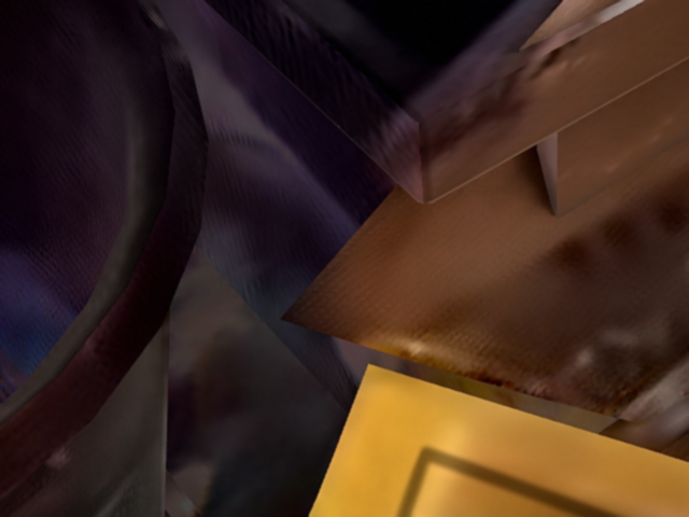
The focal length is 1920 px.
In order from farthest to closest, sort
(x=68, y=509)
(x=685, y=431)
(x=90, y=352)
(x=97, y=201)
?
(x=97, y=201), (x=685, y=431), (x=68, y=509), (x=90, y=352)

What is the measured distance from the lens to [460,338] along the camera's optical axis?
411 mm

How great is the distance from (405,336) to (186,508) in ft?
0.56

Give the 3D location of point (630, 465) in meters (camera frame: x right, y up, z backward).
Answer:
(0.056, -0.040, -0.374)

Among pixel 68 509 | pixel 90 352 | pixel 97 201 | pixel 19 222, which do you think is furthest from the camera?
pixel 19 222

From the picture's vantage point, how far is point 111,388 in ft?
1.18

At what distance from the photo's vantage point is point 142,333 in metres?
0.37

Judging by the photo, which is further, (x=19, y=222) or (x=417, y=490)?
(x=19, y=222)

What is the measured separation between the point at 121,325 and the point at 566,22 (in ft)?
0.35

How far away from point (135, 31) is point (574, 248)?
10.8 centimetres

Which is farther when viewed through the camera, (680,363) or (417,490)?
(680,363)

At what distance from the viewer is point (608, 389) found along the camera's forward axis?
0.42 metres

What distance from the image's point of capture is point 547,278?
1.384ft

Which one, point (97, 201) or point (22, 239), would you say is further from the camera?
point (22, 239)

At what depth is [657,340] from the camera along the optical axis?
427mm

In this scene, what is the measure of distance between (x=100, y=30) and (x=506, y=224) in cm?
10.1

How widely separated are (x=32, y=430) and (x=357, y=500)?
0.214 ft

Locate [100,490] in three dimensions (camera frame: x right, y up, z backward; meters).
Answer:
(-0.051, -0.049, -0.401)

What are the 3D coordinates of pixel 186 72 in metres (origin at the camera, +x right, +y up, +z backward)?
(-0.034, 0.040, -0.418)

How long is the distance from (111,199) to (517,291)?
4.10 inches

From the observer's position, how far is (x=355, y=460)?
0.38 meters

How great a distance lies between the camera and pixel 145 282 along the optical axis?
0.37m

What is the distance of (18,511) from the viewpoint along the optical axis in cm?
37.0
